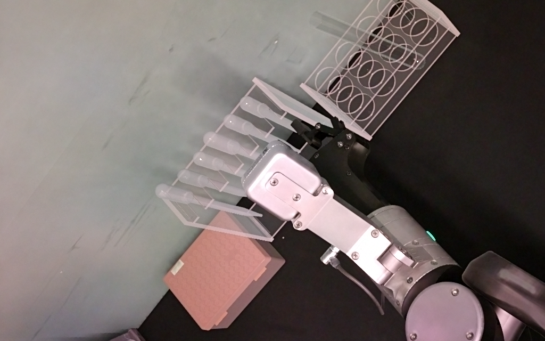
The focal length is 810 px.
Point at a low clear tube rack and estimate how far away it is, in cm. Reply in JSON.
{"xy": [360, 92], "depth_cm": 90.2}
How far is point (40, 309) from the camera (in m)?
0.850
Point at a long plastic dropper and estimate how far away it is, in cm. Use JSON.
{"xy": [189, 198], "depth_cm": 79.6}
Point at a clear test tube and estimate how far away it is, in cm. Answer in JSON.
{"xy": [386, 48], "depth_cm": 84.4}
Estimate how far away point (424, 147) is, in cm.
89.4
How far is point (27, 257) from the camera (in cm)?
77.5
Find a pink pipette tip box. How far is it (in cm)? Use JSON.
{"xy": [232, 271], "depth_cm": 91.6}
